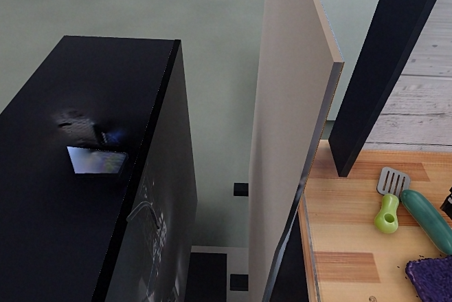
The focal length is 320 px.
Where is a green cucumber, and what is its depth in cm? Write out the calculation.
Position in the image: (428, 223)
Opposite edges: (421, 227), (439, 213)
Size in the image = √((439 − 421)² + (227 − 213)²) = 23 px
Real size ≈ 2.3 cm
Distance from the camera = focal length × real size / size in the image = 320 × 2.3 / 23 = 32.0 cm
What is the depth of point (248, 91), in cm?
133.1
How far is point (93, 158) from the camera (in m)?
0.37
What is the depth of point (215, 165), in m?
1.05
